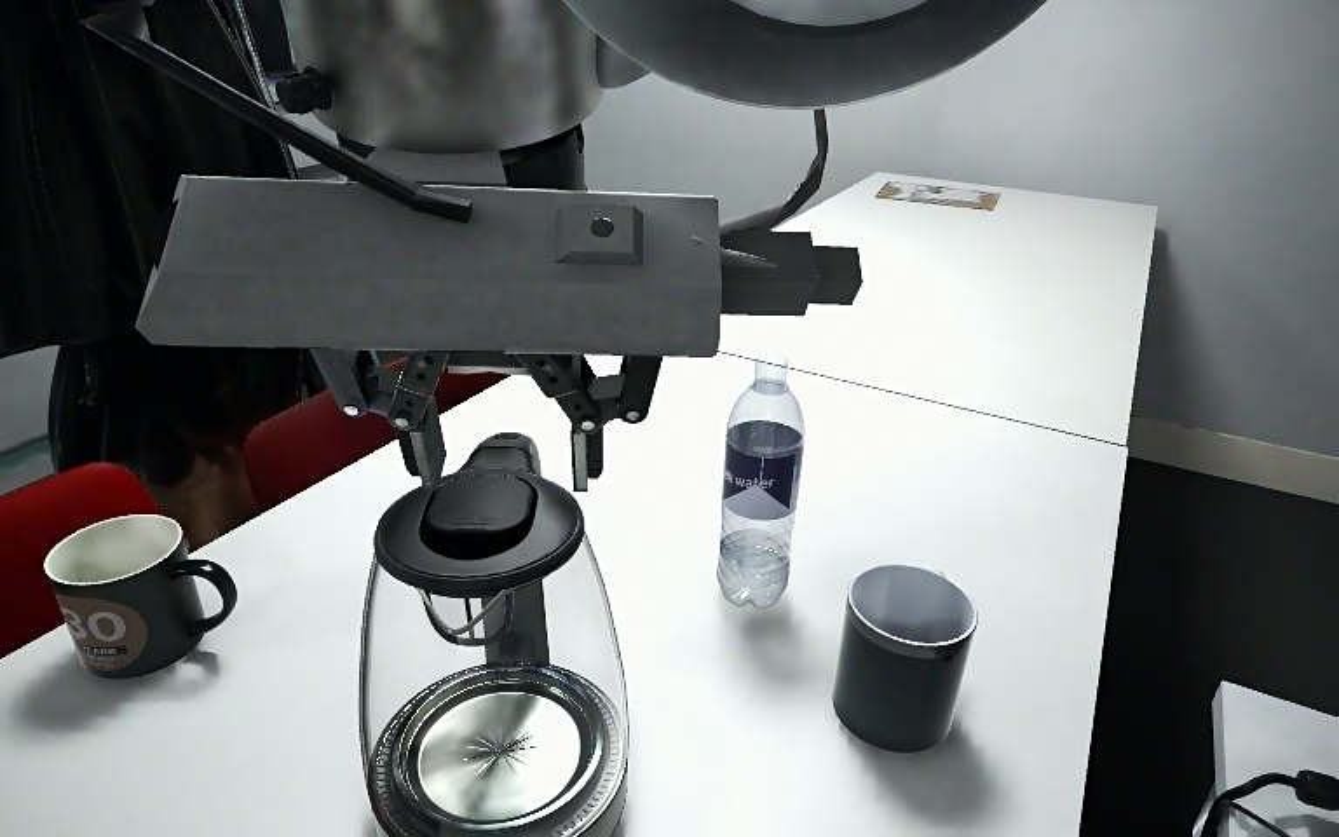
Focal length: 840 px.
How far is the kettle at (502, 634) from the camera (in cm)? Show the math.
Actual size ≈ 13.8 cm
Edge pixels: (361, 634), (616, 634)
Size in the image = 616 - 361 = 255 px
Depth = focal length × actual size / size in the image = 840 × 13.8 / 255 = 45.5 cm
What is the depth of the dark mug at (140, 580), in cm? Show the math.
Actual size ≈ 12.4 cm
Edge pixels: (115, 518), (174, 663)
Size in the image = √((174 - 115)² + (663 - 518)²) = 157 px
Depth = focal length × actual size / size in the image = 840 × 12.4 / 157 = 66.3 cm
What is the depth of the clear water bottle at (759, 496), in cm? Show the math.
Actual size ≈ 21.3 cm
Edge pixels: (751, 602), (772, 352)
Size in the image = √((772 - 751)² + (602 - 352)²) = 251 px
Depth = focal length × actual size / size in the image = 840 × 21.3 / 251 = 71.3 cm
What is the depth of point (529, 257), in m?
0.194
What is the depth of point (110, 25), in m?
0.190
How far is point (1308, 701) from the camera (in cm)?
164.4
